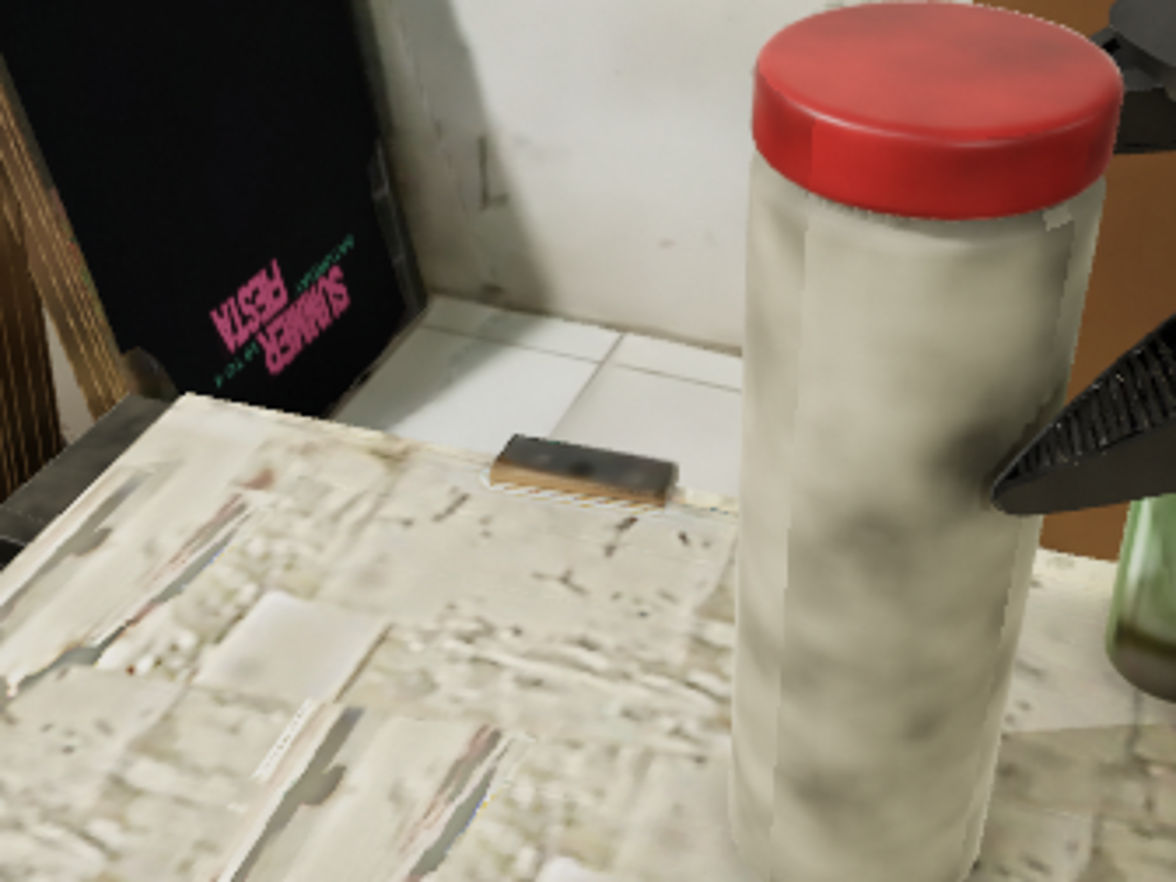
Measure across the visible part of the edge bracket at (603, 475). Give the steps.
Actual span ≈ 8.1 cm
Edges: (493, 458), (674, 486)
Span in the image = √((674 - 493)² + (486 - 458)²) = 183 px
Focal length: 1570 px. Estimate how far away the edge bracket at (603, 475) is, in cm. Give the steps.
Depth = focal length × actual span / span in the image = 1570 × 8.1 / 183 = 69.5 cm
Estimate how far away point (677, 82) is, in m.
1.943
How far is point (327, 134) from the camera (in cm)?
200.0
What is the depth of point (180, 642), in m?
0.608
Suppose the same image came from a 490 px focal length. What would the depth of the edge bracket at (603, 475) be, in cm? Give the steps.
Depth = focal length × actual span / span in the image = 490 × 8.1 / 183 = 21.7 cm
